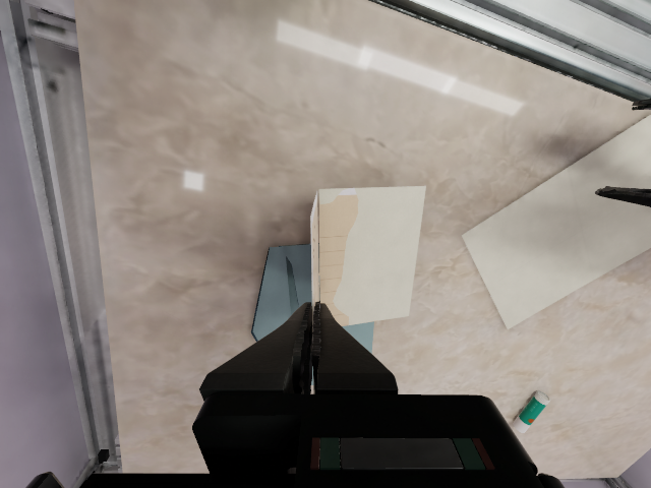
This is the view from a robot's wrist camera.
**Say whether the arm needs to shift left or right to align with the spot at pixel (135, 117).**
left

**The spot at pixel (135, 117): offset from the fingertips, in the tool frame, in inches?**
left: 6.0 in, up: 4.3 in and forward: 4.6 in

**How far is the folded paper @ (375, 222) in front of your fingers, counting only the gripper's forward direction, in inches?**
3.4 in

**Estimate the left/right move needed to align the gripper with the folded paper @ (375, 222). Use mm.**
right: 48 mm

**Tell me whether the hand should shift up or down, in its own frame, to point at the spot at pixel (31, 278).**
down

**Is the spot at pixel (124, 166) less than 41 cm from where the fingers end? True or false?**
true

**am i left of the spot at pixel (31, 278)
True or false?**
false

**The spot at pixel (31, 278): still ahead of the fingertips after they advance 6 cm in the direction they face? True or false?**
true

